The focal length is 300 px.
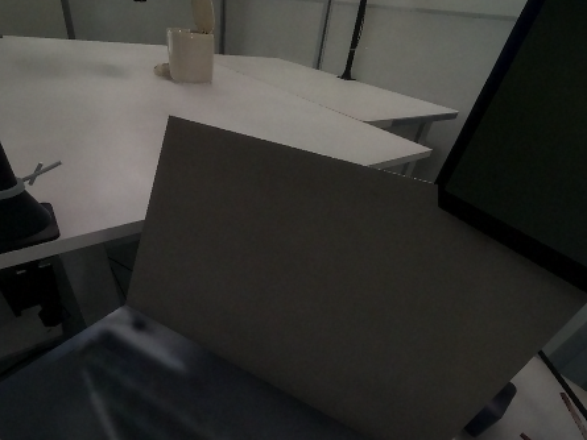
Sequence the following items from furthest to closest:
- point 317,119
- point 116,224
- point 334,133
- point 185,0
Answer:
1. point 185,0
2. point 317,119
3. point 334,133
4. point 116,224

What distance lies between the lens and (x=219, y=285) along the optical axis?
9.19 inches

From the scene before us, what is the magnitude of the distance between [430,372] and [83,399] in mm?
237

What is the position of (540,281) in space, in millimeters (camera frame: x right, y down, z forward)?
(129, 32, 165)

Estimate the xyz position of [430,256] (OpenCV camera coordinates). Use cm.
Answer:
(7.9, 2.1, 17.9)

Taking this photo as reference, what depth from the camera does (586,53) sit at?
0.123 m

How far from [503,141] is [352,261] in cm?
9.9

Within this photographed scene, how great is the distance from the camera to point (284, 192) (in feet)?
0.656

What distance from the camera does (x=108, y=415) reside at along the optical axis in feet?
0.645

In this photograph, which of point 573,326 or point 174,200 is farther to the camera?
point 573,326

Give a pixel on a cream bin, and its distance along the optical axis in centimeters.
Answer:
[187, 48], 90.6 centimeters

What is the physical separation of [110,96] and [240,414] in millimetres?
801

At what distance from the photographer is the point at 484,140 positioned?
0.496ft

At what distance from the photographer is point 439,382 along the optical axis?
192mm

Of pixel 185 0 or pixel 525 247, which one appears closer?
pixel 525 247

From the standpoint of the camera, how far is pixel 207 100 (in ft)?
2.719

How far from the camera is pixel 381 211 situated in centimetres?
18.3

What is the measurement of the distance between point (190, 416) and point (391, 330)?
15.2 centimetres
